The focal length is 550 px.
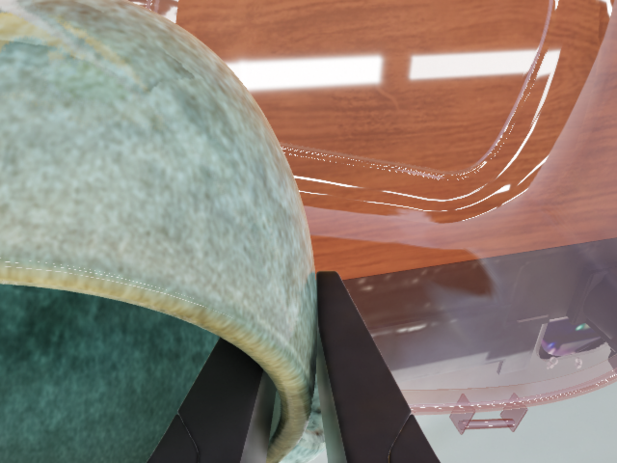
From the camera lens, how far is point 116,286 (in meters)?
0.061

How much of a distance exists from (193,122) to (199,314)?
30 mm

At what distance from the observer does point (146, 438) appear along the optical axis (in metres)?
0.132

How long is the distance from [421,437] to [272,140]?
0.189 ft

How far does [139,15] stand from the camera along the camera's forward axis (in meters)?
0.097

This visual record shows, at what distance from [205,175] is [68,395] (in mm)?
94

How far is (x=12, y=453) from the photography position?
0.125 metres

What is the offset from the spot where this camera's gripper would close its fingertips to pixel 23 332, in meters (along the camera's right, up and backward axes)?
(-0.072, -0.016, -0.035)

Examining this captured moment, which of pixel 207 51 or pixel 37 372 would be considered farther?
pixel 37 372

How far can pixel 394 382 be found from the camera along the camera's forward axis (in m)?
0.083

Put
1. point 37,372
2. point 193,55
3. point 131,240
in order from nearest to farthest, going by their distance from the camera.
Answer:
point 131,240, point 193,55, point 37,372

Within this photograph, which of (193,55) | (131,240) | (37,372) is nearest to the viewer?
(131,240)

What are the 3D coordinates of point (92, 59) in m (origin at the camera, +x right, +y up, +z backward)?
(-0.031, 0.024, -0.077)

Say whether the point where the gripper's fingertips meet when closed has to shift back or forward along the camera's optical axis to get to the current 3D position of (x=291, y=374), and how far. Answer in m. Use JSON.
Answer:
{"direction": "back", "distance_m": 0.028}

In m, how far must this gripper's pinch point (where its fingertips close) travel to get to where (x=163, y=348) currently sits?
0.057

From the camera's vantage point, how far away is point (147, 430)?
13.4cm

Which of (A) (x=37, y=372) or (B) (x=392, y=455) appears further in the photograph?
(A) (x=37, y=372)

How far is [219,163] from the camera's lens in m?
0.080

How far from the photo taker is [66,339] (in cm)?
14.9

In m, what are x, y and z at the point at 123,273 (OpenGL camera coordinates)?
(-0.021, -0.005, -0.061)

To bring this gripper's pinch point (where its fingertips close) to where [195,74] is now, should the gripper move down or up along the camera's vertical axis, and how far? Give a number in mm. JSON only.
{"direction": "up", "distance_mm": 37}

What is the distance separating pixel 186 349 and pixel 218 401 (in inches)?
2.75

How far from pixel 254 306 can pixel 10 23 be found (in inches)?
2.12

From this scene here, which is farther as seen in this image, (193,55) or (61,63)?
(193,55)

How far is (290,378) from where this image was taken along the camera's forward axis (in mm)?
82

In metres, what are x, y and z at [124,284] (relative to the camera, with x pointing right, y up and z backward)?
(-0.021, -0.006, -0.062)
